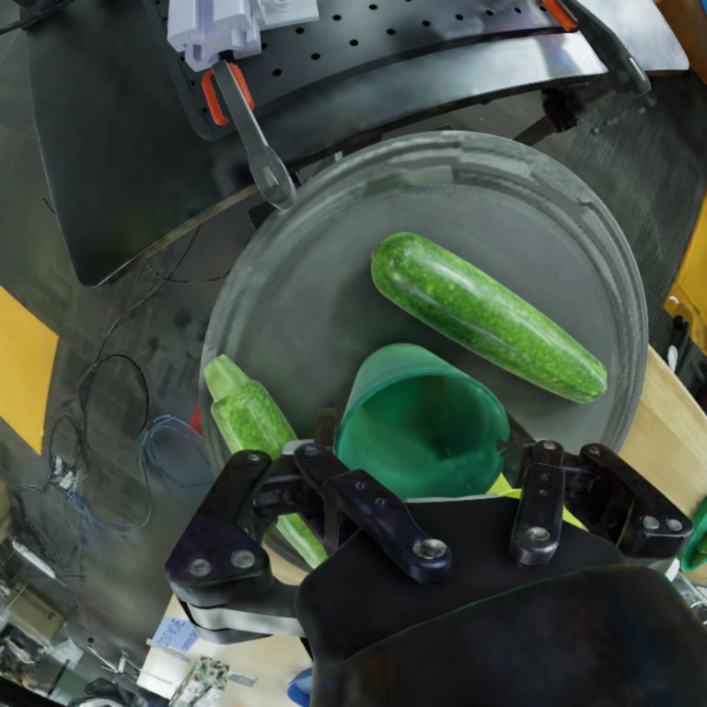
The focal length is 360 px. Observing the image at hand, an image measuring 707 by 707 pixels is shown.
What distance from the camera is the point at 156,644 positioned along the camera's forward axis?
319 millimetres

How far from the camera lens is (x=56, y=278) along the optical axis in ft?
3.05

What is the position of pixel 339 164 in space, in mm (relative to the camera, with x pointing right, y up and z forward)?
(-8, 109, 185)

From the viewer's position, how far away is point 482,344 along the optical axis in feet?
0.60

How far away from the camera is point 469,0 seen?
14.7 centimetres

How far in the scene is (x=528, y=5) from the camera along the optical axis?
0.474 ft

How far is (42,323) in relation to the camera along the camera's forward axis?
0.97m

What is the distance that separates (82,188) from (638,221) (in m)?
1.42

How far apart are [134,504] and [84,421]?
1.255ft

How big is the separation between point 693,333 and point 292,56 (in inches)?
65.73

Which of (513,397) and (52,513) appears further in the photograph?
(52,513)

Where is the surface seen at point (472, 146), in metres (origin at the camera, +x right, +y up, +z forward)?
(0.073, 0.126, 0.183)

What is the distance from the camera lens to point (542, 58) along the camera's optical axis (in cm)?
16.7

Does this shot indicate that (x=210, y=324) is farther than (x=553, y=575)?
Yes

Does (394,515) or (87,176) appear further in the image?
(87,176)

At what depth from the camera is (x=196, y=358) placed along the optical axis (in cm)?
100.3

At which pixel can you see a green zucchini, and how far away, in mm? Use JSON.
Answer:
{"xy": [521, 341], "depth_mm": 176}

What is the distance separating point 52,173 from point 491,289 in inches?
12.78
